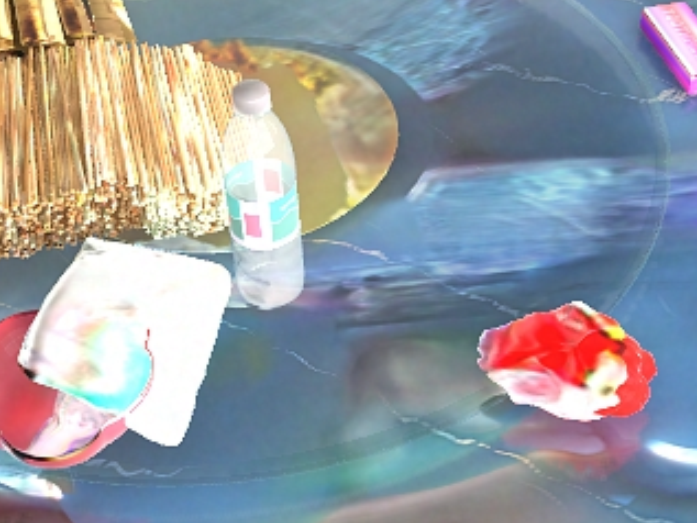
The picture puts the clear water bottle located at (x=269, y=245) at a depth of 1.166 m.
The camera sees the red crumpled wrapper located at (x=563, y=341) at a depth of 1.144 m.
From the viewpoint of this photo, pixel (x=544, y=332) is 1.151 m away.
Of the two, the small pink box located at (x=693, y=56) and the white flat packet located at (x=106, y=326), the one nearest the camera is the white flat packet.
The distance between the lens and pixel (x=93, y=453) is 1.068 m.
The distance between the lens and pixel (x=56, y=20) is 1.545 m.
